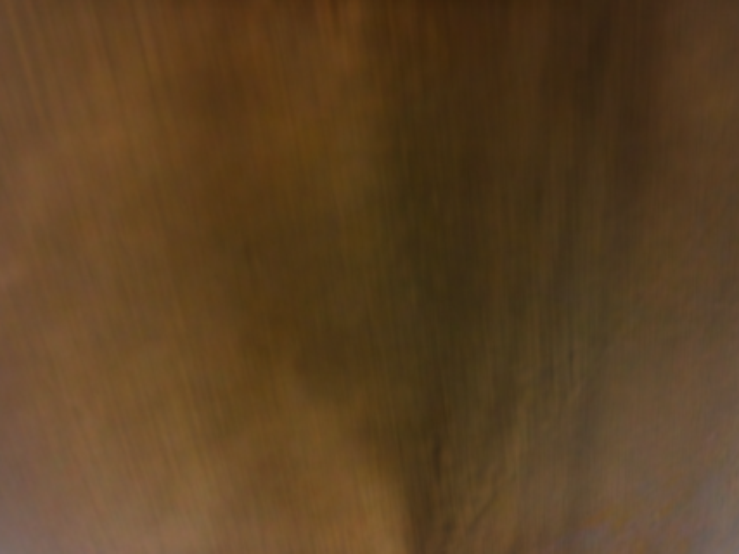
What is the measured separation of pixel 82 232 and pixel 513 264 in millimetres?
91

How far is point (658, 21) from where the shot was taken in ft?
0.431

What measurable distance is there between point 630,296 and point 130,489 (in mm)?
129

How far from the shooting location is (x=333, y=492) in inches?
5.39

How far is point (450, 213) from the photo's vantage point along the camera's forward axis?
0.127 metres

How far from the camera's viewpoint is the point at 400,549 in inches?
5.88

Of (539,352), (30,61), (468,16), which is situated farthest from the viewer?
(539,352)

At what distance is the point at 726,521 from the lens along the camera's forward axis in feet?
0.648

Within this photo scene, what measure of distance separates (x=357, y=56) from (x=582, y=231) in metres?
0.070

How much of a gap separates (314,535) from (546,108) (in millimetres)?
113

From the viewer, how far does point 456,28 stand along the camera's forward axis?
116 mm

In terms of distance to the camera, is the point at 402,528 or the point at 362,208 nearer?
the point at 362,208

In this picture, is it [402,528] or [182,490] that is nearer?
[182,490]

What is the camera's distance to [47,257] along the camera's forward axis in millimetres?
103

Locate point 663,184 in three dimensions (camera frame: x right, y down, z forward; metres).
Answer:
(0.075, -0.024, 0.145)

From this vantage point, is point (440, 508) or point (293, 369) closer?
point (293, 369)

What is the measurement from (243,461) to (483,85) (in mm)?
96

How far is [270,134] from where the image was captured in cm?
10.9

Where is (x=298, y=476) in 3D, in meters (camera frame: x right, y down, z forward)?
(-0.016, 0.046, 0.133)

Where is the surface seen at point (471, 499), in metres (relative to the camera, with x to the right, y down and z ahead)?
(0.027, 0.059, 0.153)

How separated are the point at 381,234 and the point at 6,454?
0.082 metres

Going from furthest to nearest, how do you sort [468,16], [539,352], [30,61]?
[539,352] > [468,16] > [30,61]

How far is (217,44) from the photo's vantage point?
10.2 cm
